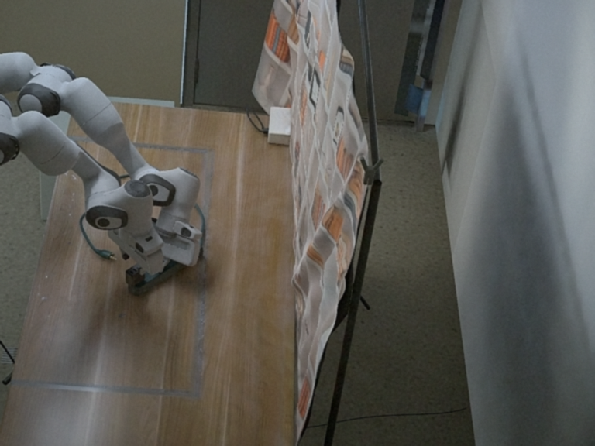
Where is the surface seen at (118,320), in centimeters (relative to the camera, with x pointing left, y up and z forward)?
(49.4, -27.1, 364.9)

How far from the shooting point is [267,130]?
432.5 centimetres

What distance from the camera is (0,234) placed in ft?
16.820

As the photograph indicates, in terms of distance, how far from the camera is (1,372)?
4.606 meters

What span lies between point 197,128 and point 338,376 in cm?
129.0

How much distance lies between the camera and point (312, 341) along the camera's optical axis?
341.4 centimetres

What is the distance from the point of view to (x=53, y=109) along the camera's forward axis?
141.88 inches

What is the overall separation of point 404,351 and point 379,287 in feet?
1.107

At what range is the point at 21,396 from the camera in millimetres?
3413

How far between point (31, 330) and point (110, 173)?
0.481 metres

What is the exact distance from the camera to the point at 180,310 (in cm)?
370.5

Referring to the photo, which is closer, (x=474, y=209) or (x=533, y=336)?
(x=533, y=336)

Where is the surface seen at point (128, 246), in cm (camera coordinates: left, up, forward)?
(46.2, -6.5, 361.8)

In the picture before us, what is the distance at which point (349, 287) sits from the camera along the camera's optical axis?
3.175m

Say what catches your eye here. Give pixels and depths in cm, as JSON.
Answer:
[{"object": "white power outlet box", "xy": [277, 125], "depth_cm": 431.1}]

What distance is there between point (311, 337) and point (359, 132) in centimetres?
67.7

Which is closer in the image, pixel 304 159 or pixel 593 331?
pixel 593 331

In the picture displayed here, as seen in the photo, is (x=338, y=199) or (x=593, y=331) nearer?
(x=338, y=199)
